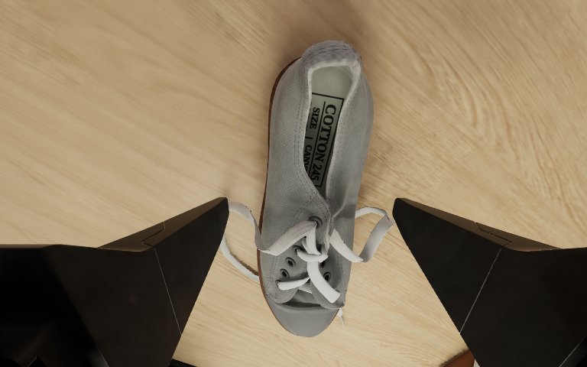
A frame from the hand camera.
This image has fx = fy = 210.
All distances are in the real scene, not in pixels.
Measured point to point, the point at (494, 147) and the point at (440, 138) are 47mm apart.
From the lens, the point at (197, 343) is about 290mm away.
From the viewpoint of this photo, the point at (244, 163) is 179mm away.
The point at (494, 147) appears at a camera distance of 173mm.
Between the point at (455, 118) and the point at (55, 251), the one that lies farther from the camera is the point at (455, 118).
